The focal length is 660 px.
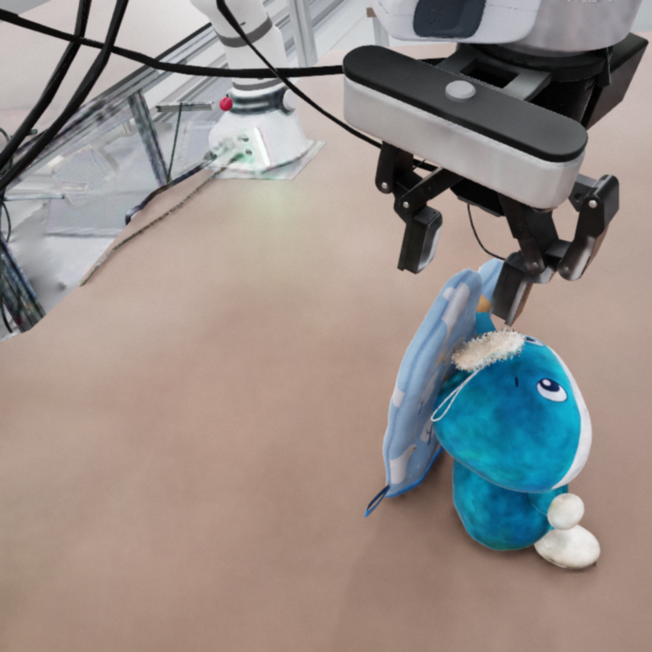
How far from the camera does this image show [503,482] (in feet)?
1.678

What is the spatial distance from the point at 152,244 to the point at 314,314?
0.385m

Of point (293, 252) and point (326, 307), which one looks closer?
point (326, 307)

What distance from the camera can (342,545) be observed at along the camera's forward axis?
0.617m

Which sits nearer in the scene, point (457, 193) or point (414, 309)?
point (457, 193)

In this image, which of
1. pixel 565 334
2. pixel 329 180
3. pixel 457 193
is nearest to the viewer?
pixel 457 193

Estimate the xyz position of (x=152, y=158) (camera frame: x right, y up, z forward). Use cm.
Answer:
(-57.6, 55.6, 218.4)

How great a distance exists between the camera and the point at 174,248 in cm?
111.0

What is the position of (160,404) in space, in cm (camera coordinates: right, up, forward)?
(-20.3, -9.7, 81.2)

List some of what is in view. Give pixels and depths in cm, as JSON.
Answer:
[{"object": "small blue doll", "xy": [530, 418], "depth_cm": 48.3}]

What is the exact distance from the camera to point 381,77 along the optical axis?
0.303m

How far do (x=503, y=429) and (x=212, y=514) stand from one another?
1.071 feet

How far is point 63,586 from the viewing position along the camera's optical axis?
633 millimetres

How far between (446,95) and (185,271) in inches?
31.63

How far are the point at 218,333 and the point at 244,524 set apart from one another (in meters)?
0.321

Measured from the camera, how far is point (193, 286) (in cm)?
100.8

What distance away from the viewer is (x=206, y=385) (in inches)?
32.51

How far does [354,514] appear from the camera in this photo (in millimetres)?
642
